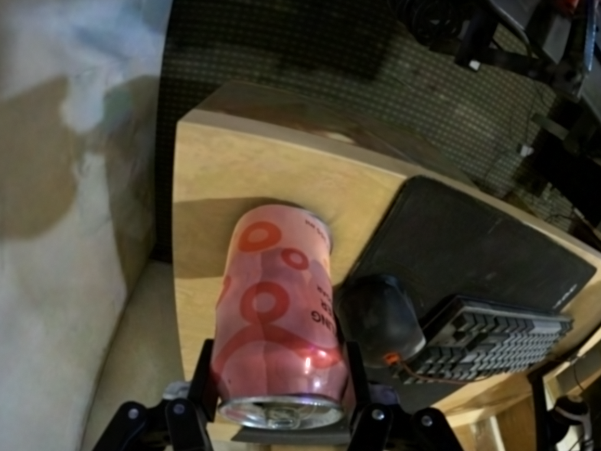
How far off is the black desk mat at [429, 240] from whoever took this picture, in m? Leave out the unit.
0.199

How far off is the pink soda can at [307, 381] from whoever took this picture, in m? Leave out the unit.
0.091

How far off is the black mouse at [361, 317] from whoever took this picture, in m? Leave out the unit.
0.208

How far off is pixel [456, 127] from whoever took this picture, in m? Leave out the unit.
0.897

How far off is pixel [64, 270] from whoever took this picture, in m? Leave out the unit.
0.462

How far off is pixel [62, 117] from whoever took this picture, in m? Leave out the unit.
0.360

